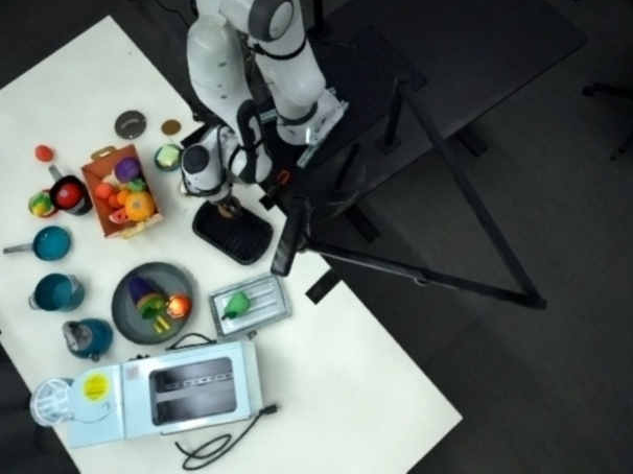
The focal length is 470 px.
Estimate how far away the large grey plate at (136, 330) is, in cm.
141.6
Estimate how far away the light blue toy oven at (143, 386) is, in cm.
120.8
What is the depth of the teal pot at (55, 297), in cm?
144.6
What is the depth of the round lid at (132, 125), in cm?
163.7
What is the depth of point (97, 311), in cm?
143.3
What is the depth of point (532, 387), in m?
2.020
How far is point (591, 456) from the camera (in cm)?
193.5
